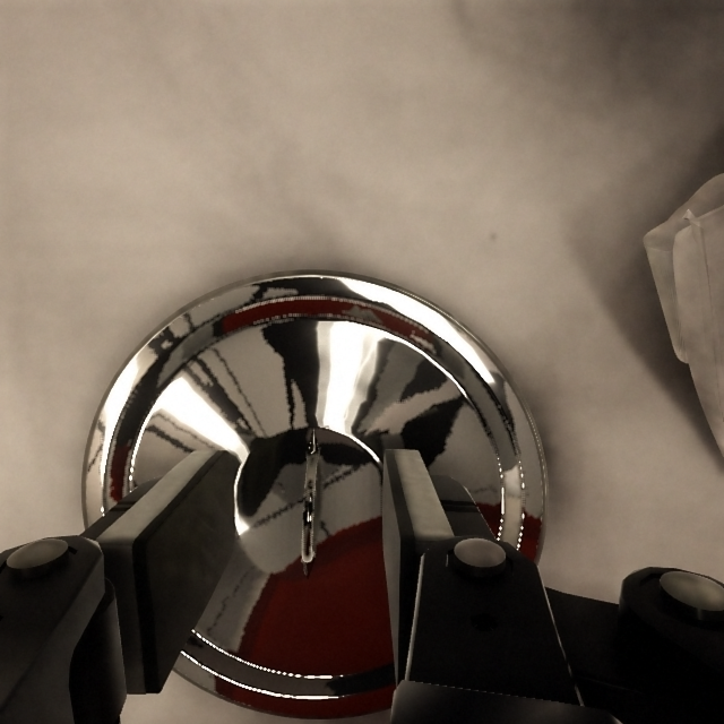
Question: distance camera the surface at <433, 46>
Use mm.
Answer: 96mm

Question: How far does the surface at <536, 472> lie from the point of view of this shot in mm?
Answer: 101mm

Question: Please determine how far apart the surface at <109, 22> and the surface at <536, 472> are. Use mm.
Answer: 125mm

Question: Please report the distance between the lens and the surface at <347, 154>. Use mm.
Answer: 99mm

